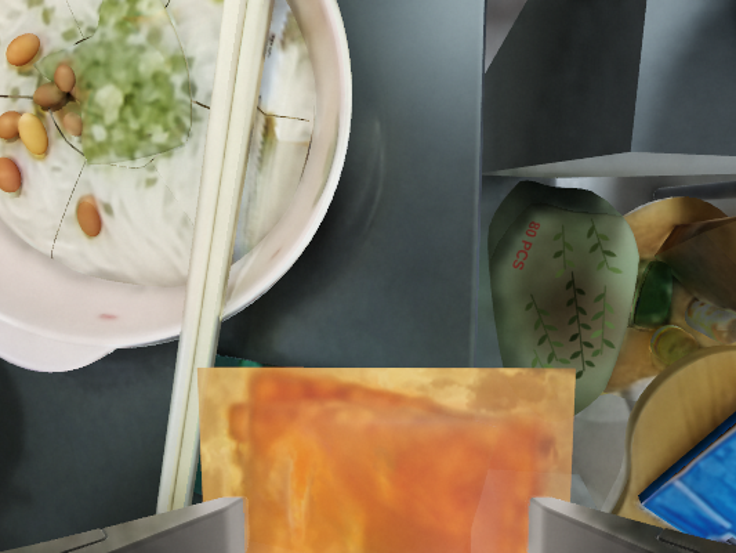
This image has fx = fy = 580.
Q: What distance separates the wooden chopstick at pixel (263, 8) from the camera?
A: 6.4 inches
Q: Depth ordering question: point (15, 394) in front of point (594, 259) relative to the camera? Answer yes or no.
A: Yes
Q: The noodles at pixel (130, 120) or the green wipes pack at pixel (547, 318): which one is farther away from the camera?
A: The green wipes pack
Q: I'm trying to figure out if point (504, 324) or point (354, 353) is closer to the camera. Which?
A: Point (354, 353)
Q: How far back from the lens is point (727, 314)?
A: 26.0 inches
